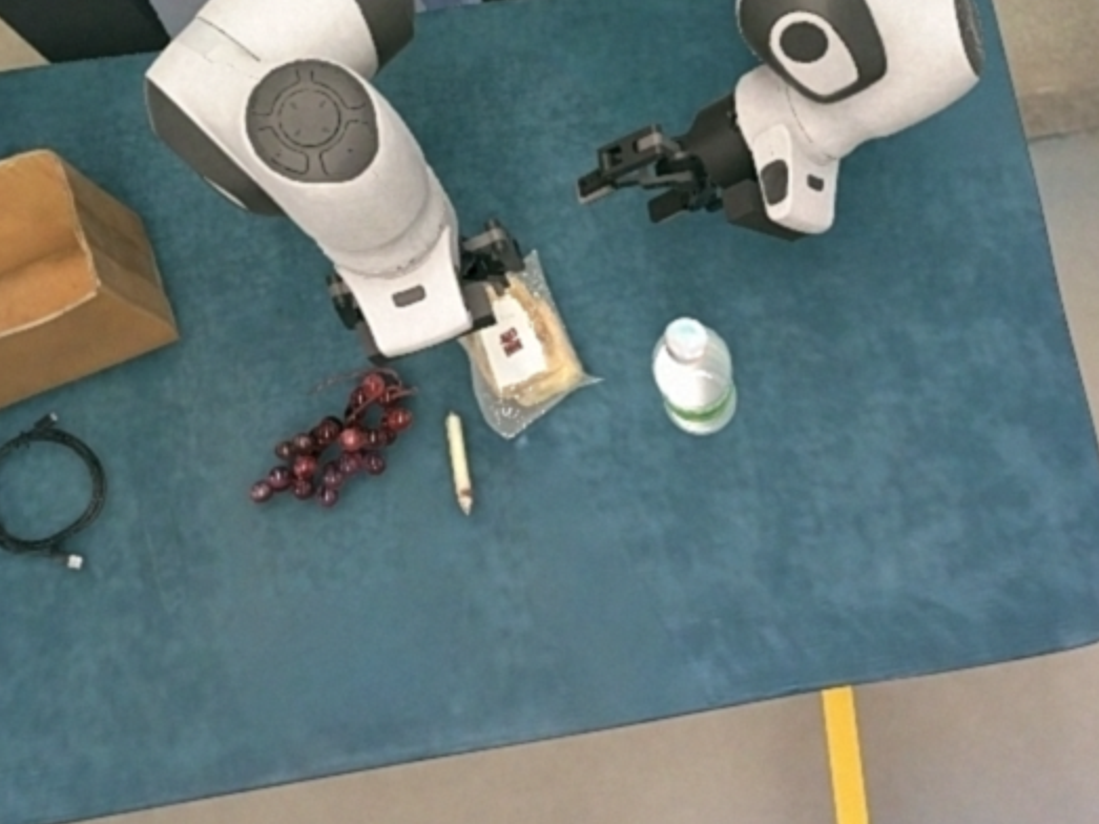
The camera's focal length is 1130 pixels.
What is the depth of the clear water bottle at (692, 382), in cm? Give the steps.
Physical span ≈ 5.8 cm
Endpoints: (660, 391), (731, 373)
Span in the image = sqrt((731 - 660)^2 + (391 - 373)^2) = 73 px
Depth = focal length * physical span / span in the image = 1130 * 5.8 / 73 = 89.8 cm
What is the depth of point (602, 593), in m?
1.02
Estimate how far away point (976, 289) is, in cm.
106.5
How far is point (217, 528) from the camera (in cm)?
102.6
